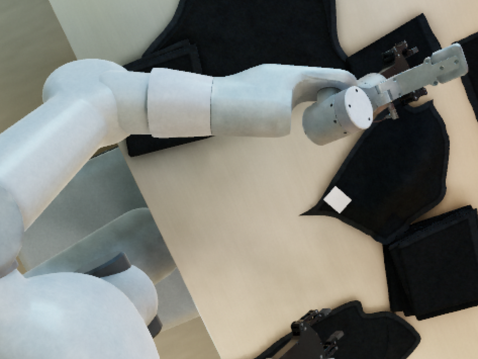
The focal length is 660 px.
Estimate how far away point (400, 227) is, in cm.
120.3
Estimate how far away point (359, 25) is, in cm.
112.9
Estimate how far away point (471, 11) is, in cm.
113.0
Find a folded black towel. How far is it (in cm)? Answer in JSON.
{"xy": [450, 279], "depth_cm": 120.7}
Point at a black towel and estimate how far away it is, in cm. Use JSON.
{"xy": [383, 170], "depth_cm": 116.1}
